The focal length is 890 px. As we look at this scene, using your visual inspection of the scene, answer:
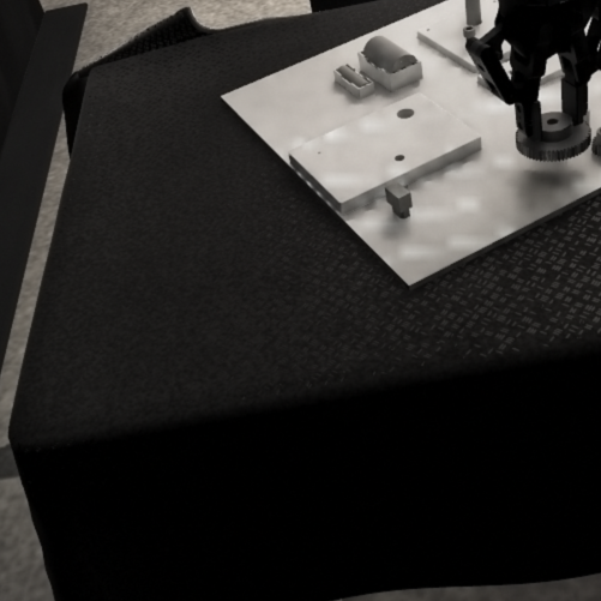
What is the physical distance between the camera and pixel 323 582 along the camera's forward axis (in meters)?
0.808

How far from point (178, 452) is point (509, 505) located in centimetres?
27.3

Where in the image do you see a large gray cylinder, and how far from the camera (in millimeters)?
(376,49), 922 millimeters

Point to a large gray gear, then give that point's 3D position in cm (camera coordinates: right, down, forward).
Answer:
(559, 139), at (21.6, -13.4, 73.6)

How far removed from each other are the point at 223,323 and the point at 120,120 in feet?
1.209

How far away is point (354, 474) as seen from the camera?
707 mm

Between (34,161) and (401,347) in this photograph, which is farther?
(34,161)

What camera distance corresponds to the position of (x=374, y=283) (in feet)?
2.363

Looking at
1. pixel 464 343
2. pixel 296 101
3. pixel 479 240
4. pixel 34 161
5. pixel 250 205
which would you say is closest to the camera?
pixel 464 343

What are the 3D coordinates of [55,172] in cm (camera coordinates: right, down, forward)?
(-66.7, -35.0, 243.8)

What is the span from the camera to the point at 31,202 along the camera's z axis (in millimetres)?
2316

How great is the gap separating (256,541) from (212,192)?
12.68 inches

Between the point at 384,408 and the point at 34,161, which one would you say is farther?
the point at 34,161

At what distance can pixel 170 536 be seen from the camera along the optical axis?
2.418 feet

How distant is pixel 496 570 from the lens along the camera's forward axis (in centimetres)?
79.5

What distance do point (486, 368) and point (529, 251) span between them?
128 mm

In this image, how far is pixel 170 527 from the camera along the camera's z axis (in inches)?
28.72

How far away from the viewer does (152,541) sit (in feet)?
2.424

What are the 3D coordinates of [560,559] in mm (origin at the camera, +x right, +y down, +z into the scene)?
(226, 224, 784)
